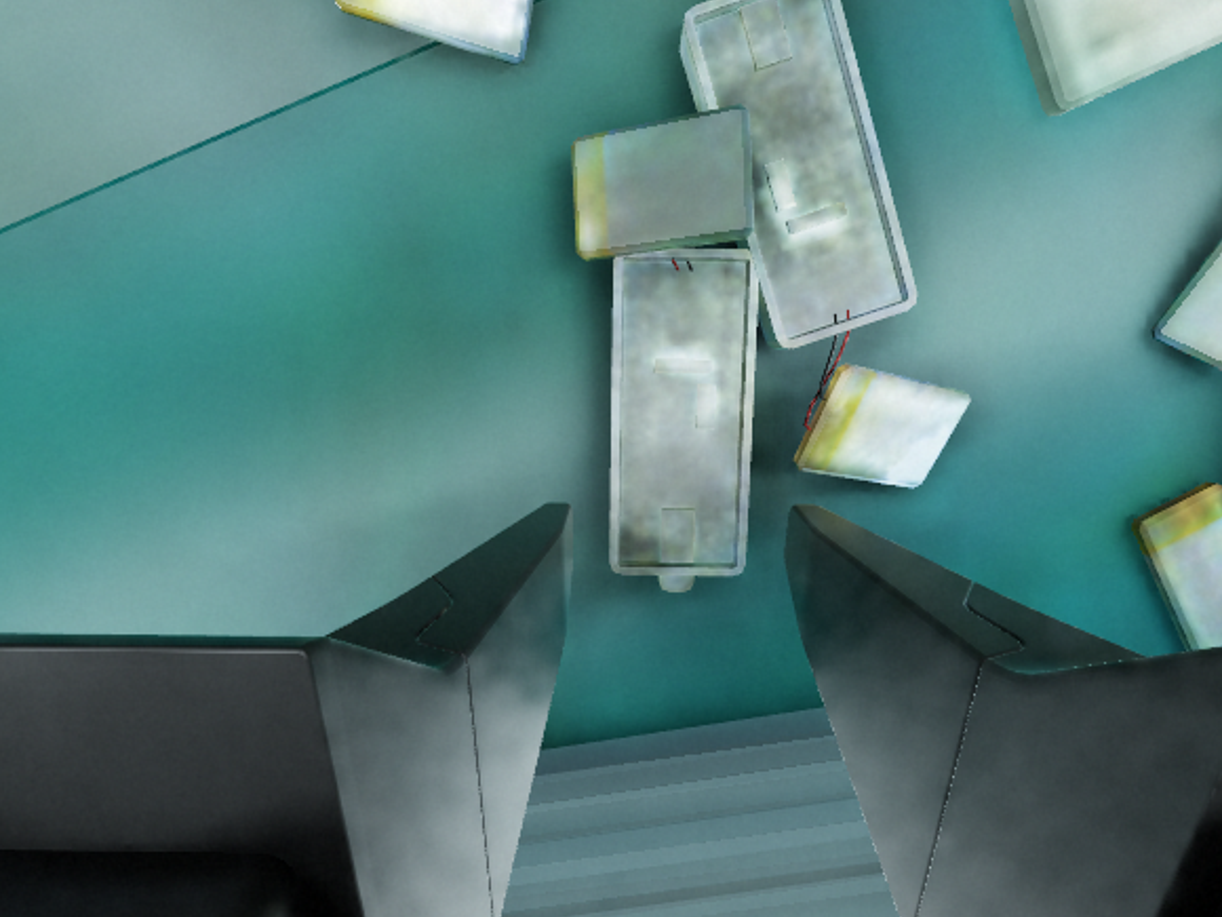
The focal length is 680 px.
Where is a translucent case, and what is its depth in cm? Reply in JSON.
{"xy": [675, 304], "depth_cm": 12.1}
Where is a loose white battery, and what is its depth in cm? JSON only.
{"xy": [1172, 540], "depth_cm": 13.3}
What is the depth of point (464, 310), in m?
0.13
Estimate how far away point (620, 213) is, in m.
0.11
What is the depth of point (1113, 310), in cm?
13.0
